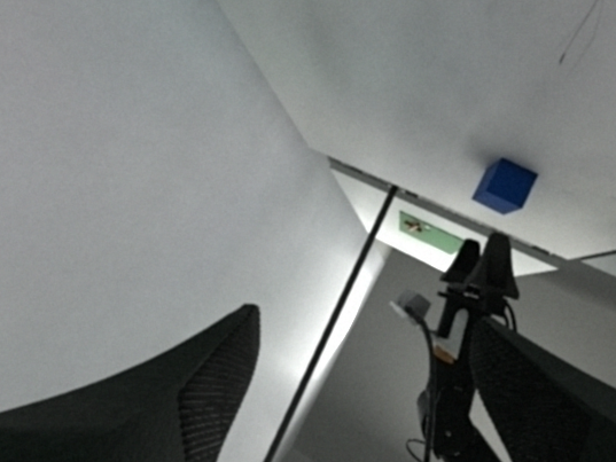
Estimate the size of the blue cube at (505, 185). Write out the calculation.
Physical size ≈ 6.9 cm
Opposite edges: (493, 210), (516, 164)
Size in the image = √((516 − 493)² + (210 − 164)²) = 51 px
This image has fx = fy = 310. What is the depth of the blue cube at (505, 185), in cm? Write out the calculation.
Distance = focal length × physical size ÷ size in the image = 310 × 6.9 ÷ 51 = 41.9 cm
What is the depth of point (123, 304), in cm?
46.1
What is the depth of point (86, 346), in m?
0.44
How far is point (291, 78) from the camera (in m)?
0.47
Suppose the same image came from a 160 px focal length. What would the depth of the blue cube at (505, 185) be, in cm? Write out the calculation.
Distance = focal length × physical size ÷ size in the image = 160 × 6.9 ÷ 51 = 21.6 cm
